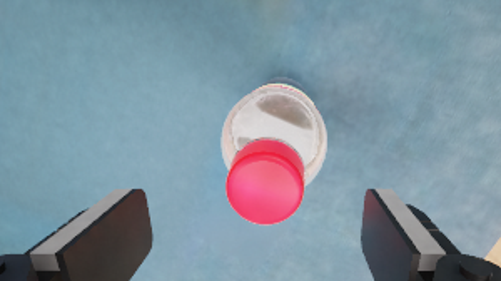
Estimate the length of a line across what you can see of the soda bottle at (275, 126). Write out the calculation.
True size ≈ 5.6 cm
Edges: (227, 115), (327, 139)
Apparent size = √((327 − 227)² + (139 − 115)²) = 103 px
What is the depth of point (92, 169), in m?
0.373
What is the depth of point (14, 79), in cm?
33.8
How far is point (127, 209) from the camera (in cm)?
8.7
